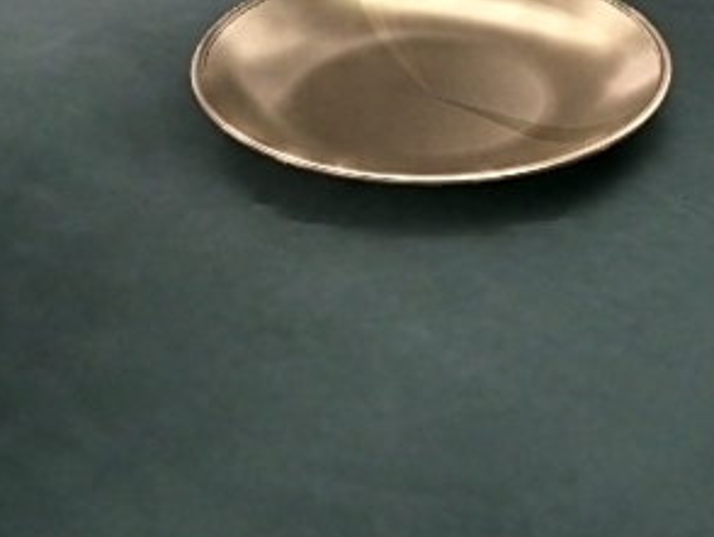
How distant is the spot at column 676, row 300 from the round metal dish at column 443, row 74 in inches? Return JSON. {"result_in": 4.8}
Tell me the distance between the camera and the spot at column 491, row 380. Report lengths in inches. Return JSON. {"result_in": 11.7}
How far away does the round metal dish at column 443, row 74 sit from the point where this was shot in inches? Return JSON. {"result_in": 16.0}
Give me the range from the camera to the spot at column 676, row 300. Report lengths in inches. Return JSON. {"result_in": 12.5}
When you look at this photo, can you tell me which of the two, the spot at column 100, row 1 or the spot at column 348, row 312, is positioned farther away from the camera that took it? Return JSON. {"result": "spot at column 100, row 1"}
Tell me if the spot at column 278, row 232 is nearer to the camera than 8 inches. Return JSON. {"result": false}
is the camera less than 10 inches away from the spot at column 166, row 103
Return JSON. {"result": false}
